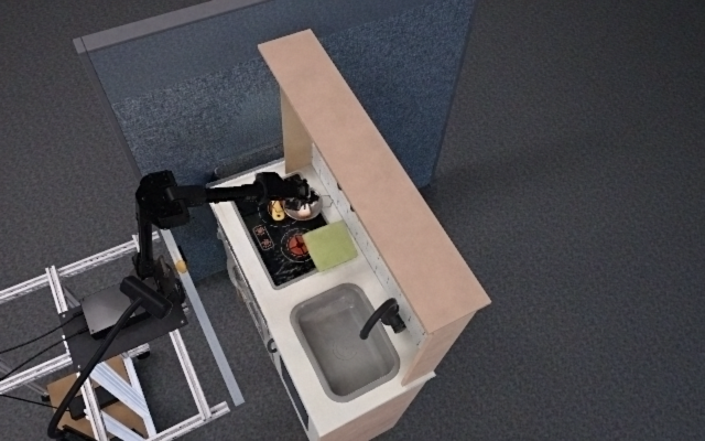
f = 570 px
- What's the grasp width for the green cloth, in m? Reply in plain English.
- Close to 0.11 meters.
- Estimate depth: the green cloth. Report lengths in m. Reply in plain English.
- That's 1.37 meters.
